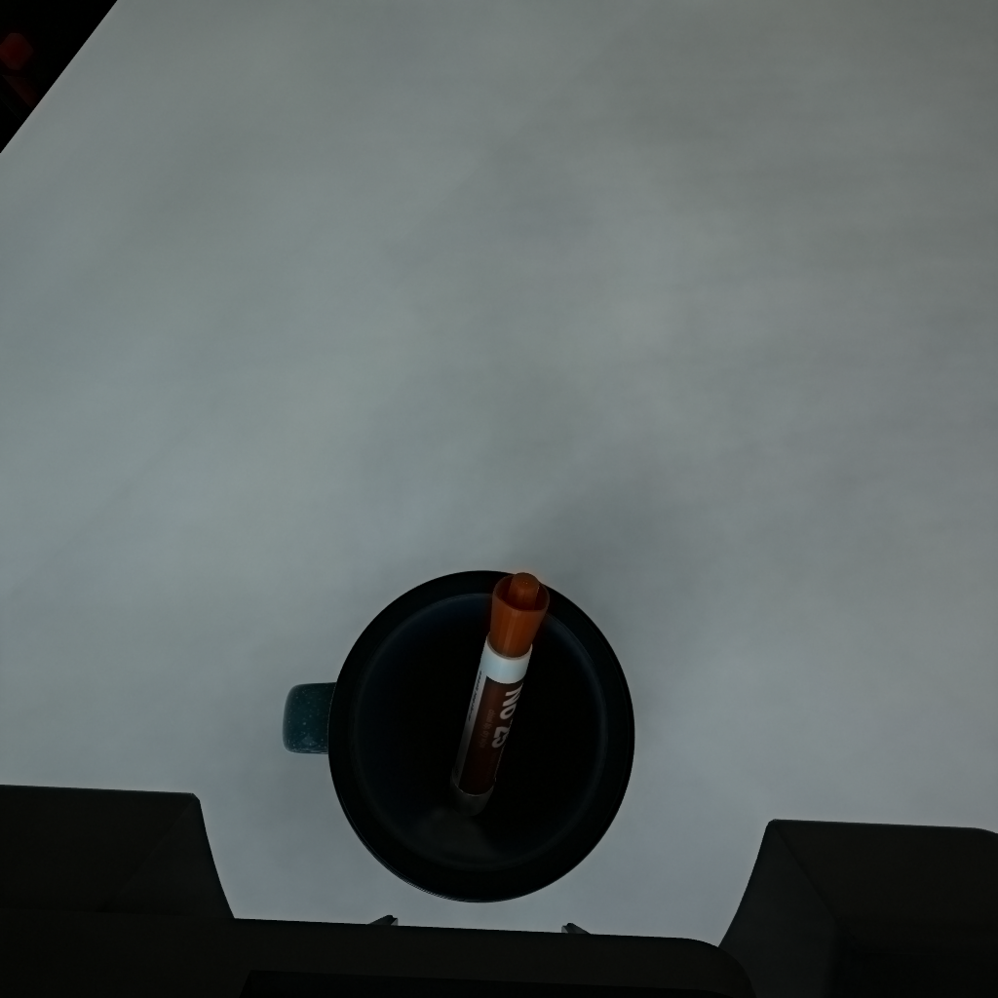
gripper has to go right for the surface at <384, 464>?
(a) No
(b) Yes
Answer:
(a) No
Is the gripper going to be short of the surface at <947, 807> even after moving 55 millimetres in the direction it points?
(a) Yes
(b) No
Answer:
(a) Yes
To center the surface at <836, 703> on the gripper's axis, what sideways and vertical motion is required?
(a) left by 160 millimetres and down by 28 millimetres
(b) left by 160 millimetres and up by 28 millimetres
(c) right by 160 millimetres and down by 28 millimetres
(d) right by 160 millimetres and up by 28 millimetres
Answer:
(c) right by 160 millimetres and down by 28 millimetres
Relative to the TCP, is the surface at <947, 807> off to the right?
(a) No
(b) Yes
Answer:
(b) Yes
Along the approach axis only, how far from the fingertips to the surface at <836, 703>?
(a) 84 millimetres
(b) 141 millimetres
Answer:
(b) 141 millimetres
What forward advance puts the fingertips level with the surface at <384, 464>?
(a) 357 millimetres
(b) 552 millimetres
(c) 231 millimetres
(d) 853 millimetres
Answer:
(c) 231 millimetres
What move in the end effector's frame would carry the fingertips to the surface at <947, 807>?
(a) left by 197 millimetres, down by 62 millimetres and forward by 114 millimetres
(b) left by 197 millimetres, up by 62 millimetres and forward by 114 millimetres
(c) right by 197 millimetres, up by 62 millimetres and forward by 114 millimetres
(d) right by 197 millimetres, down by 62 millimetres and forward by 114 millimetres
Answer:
(d) right by 197 millimetres, down by 62 millimetres and forward by 114 millimetres
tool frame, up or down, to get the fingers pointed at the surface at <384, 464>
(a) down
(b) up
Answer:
(b) up
